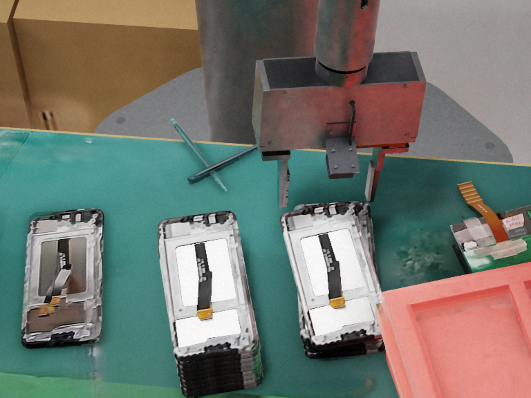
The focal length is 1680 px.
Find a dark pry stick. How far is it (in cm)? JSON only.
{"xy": [224, 162], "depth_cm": 172.4}
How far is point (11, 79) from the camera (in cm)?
250.4
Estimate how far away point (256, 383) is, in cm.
154.3
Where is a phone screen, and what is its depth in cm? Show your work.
Location: (328, 242)
Edges: (296, 285), (373, 265)
Size in the image = sqrt((373 - 296)^2 + (285 - 265)^2) = 80 px
Physical size ≈ 7.7 cm
Depth = focal length * physical size / size in the image = 1680 * 7.7 / 80 = 161.7 cm
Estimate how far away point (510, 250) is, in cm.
159.9
